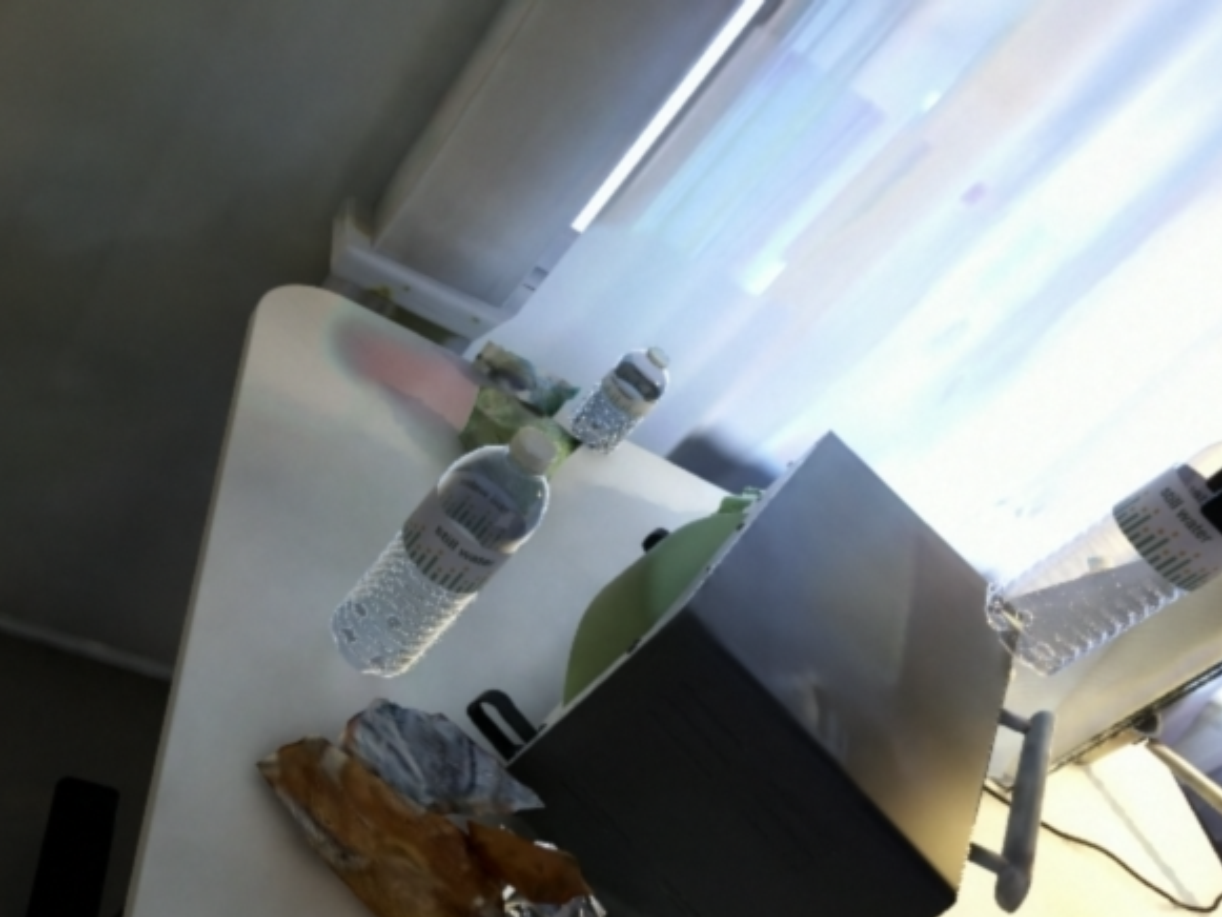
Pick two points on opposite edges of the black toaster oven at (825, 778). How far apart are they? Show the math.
True span ≈ 25.7 cm
Edge pixels: (629, 566), (947, 910)
Span in pixels = √((947 − 629)² + (910 − 566)²) = 468 px
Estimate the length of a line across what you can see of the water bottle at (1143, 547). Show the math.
True span ≈ 6.2 cm
Edge pixels: (1116, 502), (1175, 598)
Span in pixels = √((1175 − 1116)² + (598 − 502)²) = 113 px
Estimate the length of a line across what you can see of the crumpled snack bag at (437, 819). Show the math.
True span ≈ 10.8 cm
Edge pixels: (345, 885), (506, 771)
Span in pixels = √((506 − 345)² + (885 − 771)²) = 197 px
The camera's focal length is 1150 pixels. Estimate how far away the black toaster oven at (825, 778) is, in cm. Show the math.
Depth = focal length × true span ÷ span in pixels = 1150 × 25.7 ÷ 468 = 63.2 cm
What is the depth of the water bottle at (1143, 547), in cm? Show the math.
Depth = focal length × true span ÷ span in pixels = 1150 × 6.2 ÷ 113 = 63.1 cm
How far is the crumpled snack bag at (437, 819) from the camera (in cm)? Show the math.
Depth = focal length × true span ÷ span in pixels = 1150 × 10.8 ÷ 197 = 63.0 cm
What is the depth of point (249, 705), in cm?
66.2
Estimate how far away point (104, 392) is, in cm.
123.5
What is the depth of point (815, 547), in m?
0.738
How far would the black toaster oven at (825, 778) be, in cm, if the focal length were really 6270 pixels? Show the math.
Depth = focal length × true span ÷ span in pixels = 6270 × 25.7 ÷ 468 = 344.3 cm
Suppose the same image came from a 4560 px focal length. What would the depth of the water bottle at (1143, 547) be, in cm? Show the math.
Depth = focal length × true span ÷ span in pixels = 4560 × 6.2 ÷ 113 = 250.2 cm
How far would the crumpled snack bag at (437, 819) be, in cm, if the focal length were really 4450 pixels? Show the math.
Depth = focal length × true span ÷ span in pixels = 4450 × 10.8 ÷ 197 = 244.0 cm
